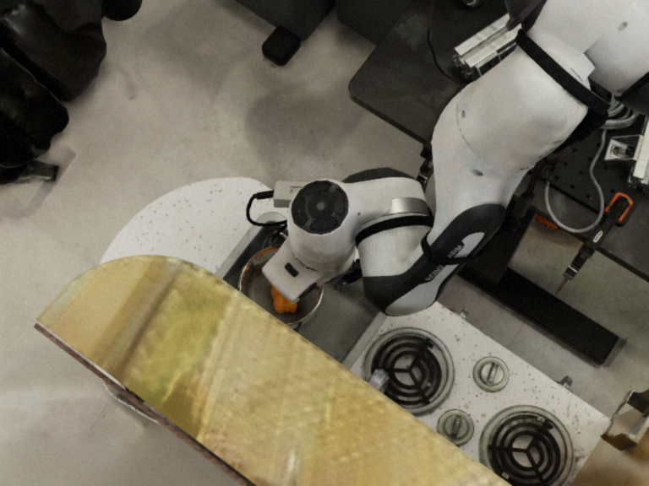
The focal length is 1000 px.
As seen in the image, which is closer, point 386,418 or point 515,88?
point 515,88

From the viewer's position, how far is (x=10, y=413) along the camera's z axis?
6.690ft

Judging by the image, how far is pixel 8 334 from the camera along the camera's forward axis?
209.0cm

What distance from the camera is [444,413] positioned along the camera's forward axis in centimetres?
145.7

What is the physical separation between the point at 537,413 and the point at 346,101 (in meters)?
1.008

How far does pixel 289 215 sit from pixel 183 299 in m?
0.192

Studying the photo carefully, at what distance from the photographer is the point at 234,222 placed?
155.7 cm

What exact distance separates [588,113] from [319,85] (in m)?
1.314

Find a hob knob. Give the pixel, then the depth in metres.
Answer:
(493,376), 1.454 metres

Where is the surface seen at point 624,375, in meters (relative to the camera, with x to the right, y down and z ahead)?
(0.613, 0.271, 2.041)

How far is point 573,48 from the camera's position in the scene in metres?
0.950

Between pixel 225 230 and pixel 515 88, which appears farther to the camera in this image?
pixel 225 230

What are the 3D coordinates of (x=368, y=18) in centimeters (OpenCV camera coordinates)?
(9.5, -49.1, 218.1)

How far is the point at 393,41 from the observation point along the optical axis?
149.2 centimetres

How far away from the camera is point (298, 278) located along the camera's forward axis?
1312 millimetres

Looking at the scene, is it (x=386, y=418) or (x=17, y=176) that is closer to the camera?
(x=386, y=418)

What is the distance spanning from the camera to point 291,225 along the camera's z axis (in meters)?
1.207

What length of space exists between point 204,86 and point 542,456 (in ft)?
3.981
